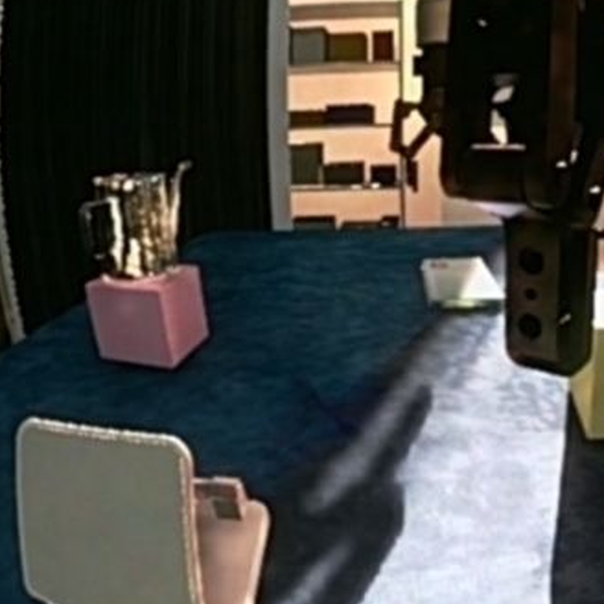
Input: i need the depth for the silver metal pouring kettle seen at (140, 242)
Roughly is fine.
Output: 39 cm
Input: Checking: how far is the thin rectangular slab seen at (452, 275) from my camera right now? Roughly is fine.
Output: 56 cm
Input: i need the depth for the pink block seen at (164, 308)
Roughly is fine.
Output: 39 cm
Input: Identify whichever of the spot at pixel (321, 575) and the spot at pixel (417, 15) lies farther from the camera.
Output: the spot at pixel (417, 15)
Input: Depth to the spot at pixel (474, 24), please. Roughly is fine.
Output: 8 cm
